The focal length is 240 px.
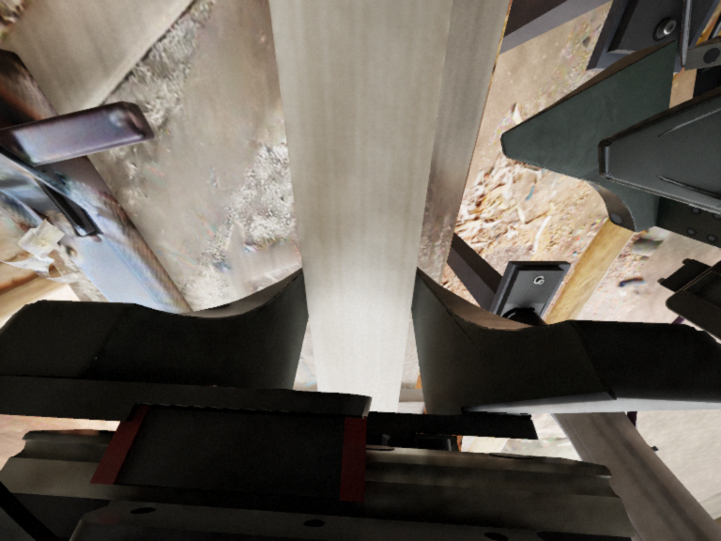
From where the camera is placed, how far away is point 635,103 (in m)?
0.118

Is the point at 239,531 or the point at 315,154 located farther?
the point at 315,154

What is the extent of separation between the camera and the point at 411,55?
8.2cm

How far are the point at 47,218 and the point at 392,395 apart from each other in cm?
39.4

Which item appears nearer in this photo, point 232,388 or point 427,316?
point 232,388

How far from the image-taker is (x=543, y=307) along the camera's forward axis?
0.404 meters

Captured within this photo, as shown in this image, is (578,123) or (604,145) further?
(578,123)

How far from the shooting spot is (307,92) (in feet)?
0.290

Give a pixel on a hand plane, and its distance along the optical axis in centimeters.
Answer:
[39,159], 21.2 centimeters

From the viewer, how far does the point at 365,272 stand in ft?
0.406

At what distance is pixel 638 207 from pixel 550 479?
0.198m

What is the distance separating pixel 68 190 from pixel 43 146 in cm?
4.3

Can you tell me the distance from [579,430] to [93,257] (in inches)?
22.18

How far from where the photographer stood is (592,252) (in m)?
0.959

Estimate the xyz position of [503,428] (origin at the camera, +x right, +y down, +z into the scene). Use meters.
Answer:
(0.042, 0.046, 0.069)

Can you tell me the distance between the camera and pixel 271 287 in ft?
0.336

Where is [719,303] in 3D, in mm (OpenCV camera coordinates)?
(212, 20, 139)

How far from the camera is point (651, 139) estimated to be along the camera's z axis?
0.223 feet
